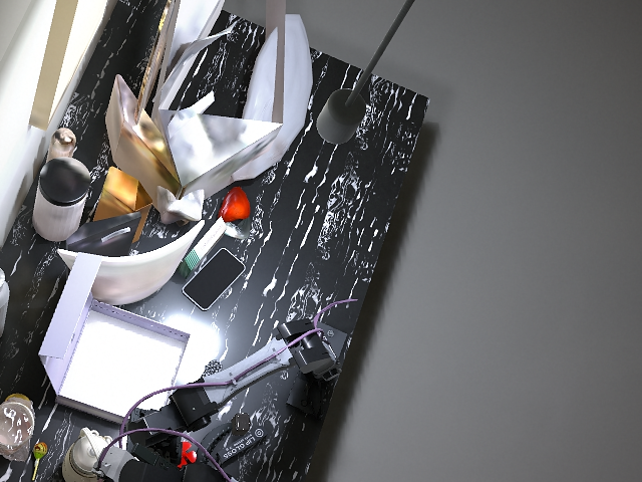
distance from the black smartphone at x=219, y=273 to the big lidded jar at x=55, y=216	0.40 m
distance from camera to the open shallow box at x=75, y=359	3.00 m
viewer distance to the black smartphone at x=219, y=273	3.15 m
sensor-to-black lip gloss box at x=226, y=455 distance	2.99 m
